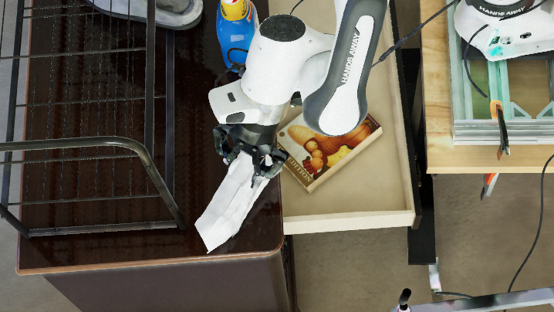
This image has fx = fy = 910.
The z-distance from the camera to the black metal shoe rack located at [172, 206] is 5 feet.
Comparing the spot at [548, 174] with the white cloth located at [235, 187], the object at greater depth is the spot at [548, 174].
The camera depth at the spot at [471, 39] is 6 feet.
